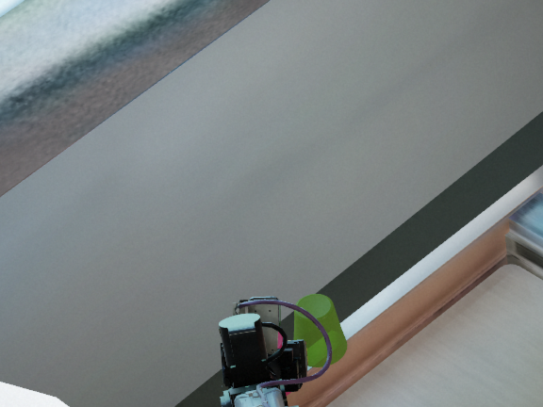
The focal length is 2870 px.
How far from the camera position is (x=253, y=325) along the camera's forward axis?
3804mm

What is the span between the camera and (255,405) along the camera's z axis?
11.954 feet

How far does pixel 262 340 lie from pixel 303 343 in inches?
5.49

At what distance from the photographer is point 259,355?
3.807 meters

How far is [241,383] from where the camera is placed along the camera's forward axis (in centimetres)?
381.4

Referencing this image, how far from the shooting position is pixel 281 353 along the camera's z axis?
152.71 inches

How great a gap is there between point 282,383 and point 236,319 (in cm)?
13.3

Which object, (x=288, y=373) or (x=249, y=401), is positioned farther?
(x=288, y=373)

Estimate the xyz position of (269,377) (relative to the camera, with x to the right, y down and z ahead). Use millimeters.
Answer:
(-3, 231, 3815)

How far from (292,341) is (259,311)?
2.82 inches

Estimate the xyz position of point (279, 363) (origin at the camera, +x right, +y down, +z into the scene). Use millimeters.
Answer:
(11, 219, 3934)

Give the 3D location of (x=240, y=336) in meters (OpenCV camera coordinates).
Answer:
(-0.041, 0.176, 3.799)

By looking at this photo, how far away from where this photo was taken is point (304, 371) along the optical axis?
156.32 inches

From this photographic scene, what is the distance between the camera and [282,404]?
3.731 metres

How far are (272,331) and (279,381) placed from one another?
17.2 cm

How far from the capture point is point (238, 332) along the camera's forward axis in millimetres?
3799

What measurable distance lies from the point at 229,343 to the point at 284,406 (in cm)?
13.5

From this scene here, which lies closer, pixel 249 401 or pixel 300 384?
pixel 249 401

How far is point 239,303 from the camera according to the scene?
12.813 feet

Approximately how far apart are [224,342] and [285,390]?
0.158 m
